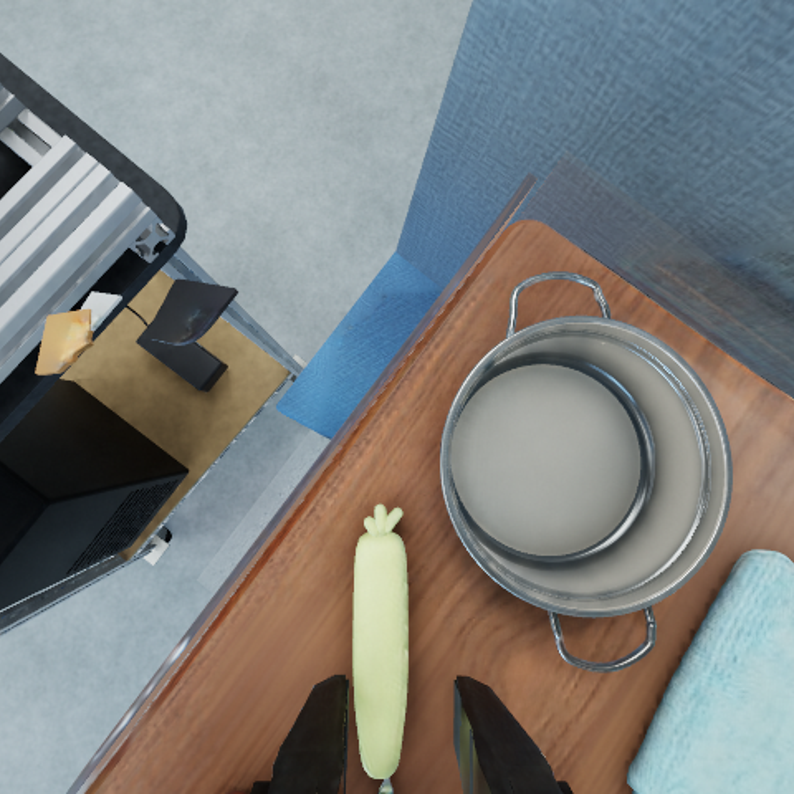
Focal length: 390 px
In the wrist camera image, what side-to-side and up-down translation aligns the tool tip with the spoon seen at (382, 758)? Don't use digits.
Left by six millimetres, down by twenty millimetres
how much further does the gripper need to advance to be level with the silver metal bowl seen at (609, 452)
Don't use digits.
Twenty-one millimetres
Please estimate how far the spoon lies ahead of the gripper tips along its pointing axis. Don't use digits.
Eight millimetres
